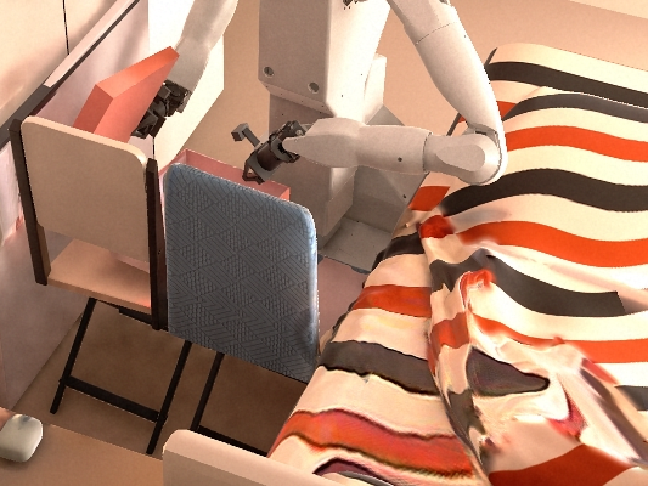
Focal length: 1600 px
The camera sees the coral box lid @ (130, 92) at a depth of 3.6 m.
The estimated distance from the spot at (546, 68) to the beige folding chair @ (89, 197) is 1.4 m.
The direct distance between the spot at (280, 193) and the small rounded silvery block @ (26, 441) works out to 1.0 m.
For the spot at (546, 68) versus the small rounded silvery block @ (26, 441), the deeper object is the spot at (546, 68).
In this photo, of the beige folding chair @ (89, 197) and the spot at (361, 193), the one closer to the camera is the beige folding chair @ (89, 197).
